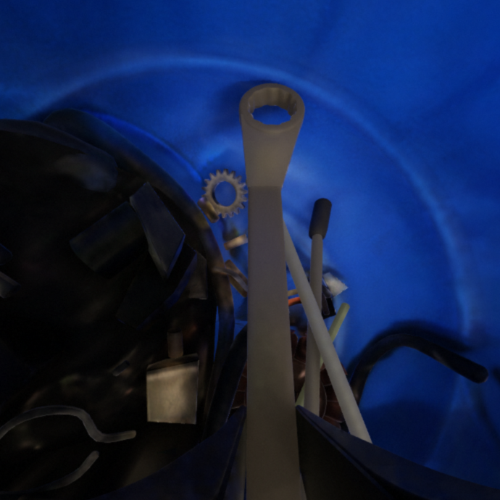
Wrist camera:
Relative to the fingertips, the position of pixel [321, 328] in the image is higher.
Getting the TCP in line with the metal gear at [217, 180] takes 0.039 meters to the left and 0.089 meters up.
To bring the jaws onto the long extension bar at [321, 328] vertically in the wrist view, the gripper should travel 0.004 meters up.
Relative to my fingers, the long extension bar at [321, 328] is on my right.
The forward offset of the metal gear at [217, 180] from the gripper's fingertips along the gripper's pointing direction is 0.164 meters.
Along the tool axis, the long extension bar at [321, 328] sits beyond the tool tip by 0.055 meters.
